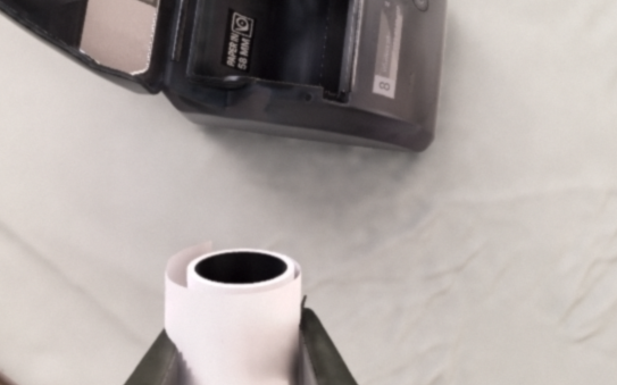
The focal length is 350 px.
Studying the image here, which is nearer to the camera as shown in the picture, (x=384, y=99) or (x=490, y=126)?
(x=384, y=99)

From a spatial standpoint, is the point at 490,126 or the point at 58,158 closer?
the point at 58,158

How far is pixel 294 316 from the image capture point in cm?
8.6

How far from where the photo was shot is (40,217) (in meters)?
0.17

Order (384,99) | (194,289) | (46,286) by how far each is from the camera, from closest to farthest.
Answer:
1. (194,289)
2. (384,99)
3. (46,286)

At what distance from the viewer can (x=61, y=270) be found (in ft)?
0.56

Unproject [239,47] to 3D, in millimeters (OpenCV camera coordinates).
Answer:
(-38, -75, 172)

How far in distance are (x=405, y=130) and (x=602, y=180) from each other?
11.6 centimetres

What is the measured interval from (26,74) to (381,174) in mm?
201

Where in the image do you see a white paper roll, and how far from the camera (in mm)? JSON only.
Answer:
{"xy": [233, 324], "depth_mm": 75}

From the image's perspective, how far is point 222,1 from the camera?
0.530ft

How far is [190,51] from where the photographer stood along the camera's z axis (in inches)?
5.37

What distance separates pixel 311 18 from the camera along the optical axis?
173 millimetres

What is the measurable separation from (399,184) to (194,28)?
0.410ft

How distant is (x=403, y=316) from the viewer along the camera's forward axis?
7.50 inches

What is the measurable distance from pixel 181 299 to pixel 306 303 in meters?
0.12

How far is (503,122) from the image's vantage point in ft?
0.65

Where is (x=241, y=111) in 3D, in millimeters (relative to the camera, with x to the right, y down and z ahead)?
(-30, -35, 144)
